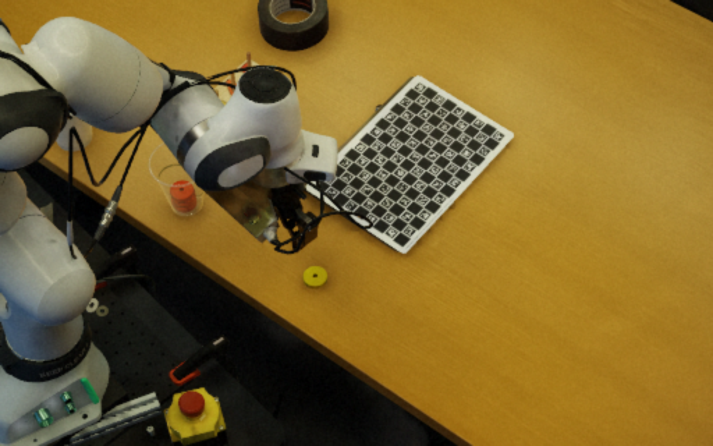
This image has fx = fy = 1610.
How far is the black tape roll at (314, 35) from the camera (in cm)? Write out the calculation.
True size: about 11.9 cm
Opposite edges: (259, 25), (328, 25)
Size in the image = 328 - 259 = 69 px
Depth = focal length * true size / size in the image = 1610 * 11.9 / 69 = 277.7 cm
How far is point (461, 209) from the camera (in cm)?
254.2
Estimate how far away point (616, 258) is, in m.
2.48
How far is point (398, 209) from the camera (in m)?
2.53
